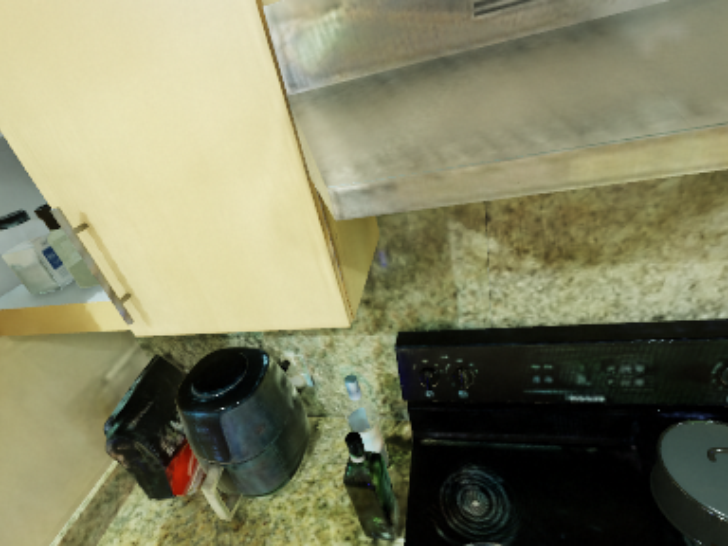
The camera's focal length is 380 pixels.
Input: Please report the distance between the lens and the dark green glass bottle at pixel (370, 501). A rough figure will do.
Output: Around 76 centimetres.
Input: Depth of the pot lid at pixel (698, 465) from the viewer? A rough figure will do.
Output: Roughly 70 centimetres.
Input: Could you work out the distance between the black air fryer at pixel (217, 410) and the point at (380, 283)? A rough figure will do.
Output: It comes to 47 centimetres.
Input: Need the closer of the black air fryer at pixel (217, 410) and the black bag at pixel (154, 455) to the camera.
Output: The closer one is the black air fryer.
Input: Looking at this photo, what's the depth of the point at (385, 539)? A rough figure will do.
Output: The depth is 84 centimetres.
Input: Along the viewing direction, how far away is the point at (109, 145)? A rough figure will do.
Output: The depth is 47 centimetres.
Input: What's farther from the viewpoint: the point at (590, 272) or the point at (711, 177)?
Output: The point at (590, 272) is the more distant one.
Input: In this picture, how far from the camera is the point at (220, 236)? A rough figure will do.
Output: Maybe 51 centimetres.
